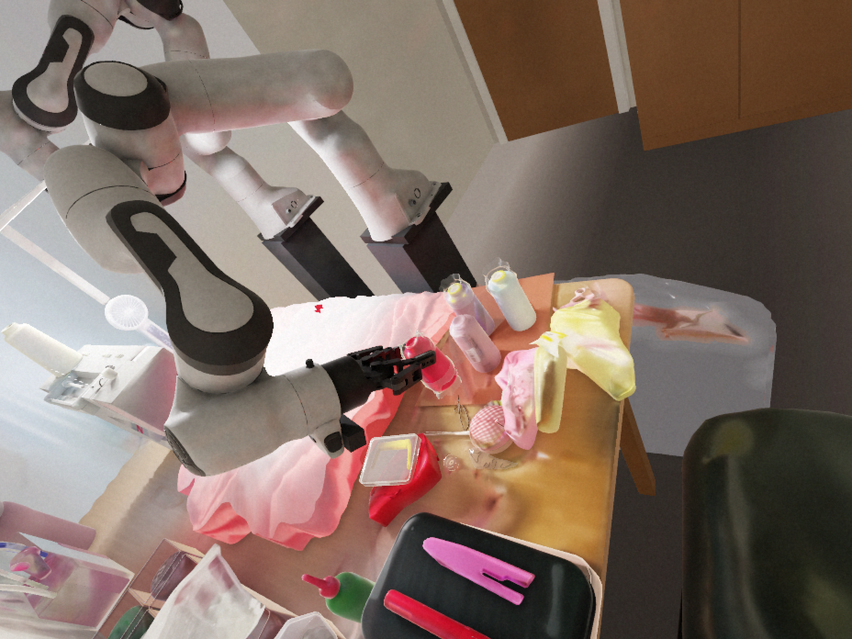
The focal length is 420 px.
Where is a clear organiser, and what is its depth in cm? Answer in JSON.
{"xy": [25, 580], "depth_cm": 68.5}
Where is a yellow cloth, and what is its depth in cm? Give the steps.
Position in the image: (593, 345)
Opposite edges: (553, 313), (634, 366)
Span in pixels = sqrt((634 - 553)**2 + (366 - 313)**2) = 97 px
Real span ~ 15.0 cm
Distance from the camera = focal length * real span / span in pixels = 420 * 15.0 / 97 = 64.9 cm
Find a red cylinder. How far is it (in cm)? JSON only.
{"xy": [450, 382], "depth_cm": 69.3}
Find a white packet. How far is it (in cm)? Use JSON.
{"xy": [207, 606], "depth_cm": 56.7}
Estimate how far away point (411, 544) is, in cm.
49.8
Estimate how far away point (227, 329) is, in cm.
42.9
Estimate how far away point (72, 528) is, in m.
0.92
